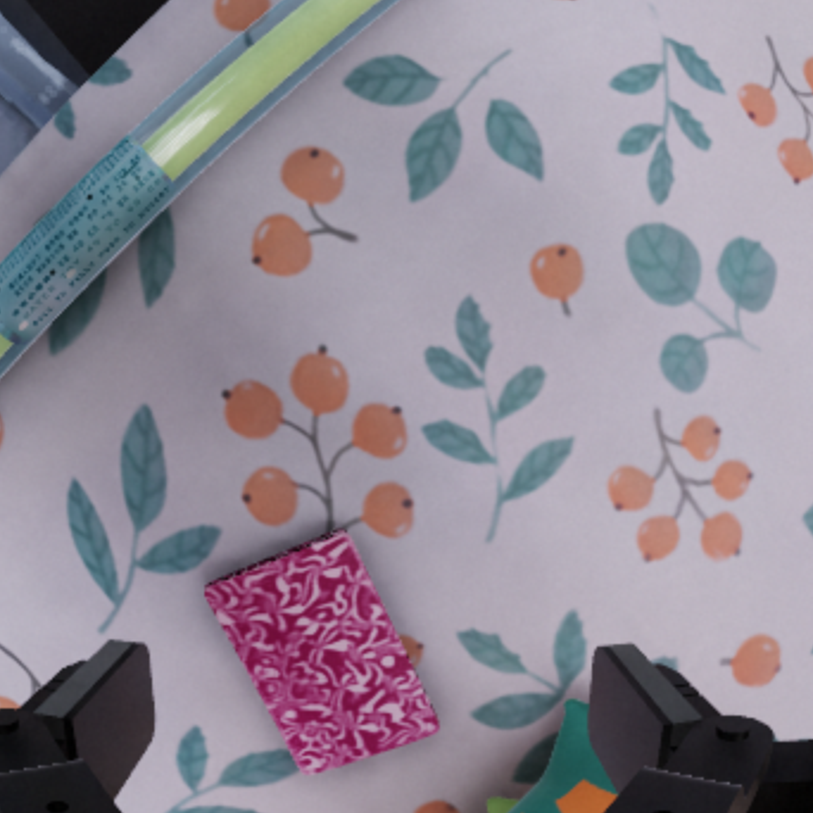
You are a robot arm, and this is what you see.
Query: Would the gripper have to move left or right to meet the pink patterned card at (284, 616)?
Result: Left.
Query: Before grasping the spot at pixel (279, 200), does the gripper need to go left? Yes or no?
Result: Yes.
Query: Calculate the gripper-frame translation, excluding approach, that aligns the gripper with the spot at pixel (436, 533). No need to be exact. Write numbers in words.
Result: Right two centimetres, up zero centimetres.
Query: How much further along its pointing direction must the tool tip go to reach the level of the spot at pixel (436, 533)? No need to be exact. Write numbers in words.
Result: Thirteen centimetres.
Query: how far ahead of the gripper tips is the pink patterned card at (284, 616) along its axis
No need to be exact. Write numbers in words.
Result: Twelve centimetres.
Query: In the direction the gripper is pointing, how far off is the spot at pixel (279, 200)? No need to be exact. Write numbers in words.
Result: Twelve centimetres.
